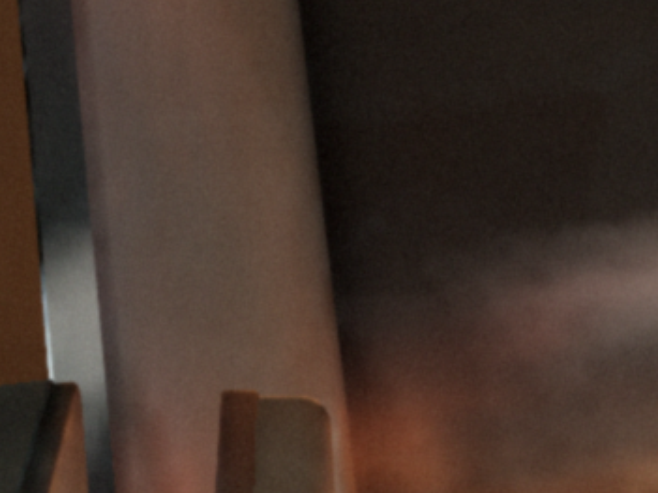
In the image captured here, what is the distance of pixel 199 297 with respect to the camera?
0.485 feet

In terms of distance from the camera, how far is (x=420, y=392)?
0.236 m

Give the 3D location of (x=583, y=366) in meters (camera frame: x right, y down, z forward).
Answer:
(0.038, 0.018, 0.233)

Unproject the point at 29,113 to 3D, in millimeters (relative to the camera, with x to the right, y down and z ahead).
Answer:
(-24, -10, 123)

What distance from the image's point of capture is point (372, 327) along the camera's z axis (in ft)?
0.786

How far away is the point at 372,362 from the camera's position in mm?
238

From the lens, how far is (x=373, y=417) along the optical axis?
0.775 feet

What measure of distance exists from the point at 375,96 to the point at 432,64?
10mm

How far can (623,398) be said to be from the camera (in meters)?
0.231

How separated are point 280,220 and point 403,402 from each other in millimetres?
47

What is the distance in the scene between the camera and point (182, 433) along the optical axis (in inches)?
5.23

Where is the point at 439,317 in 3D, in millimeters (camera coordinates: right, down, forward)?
(17, 11, 238)

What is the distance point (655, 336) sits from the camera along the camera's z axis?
9.15 inches

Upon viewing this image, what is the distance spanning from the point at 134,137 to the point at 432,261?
113mm

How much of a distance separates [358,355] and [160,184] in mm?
104

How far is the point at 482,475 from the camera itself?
9.12 inches

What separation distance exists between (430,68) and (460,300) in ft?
0.123
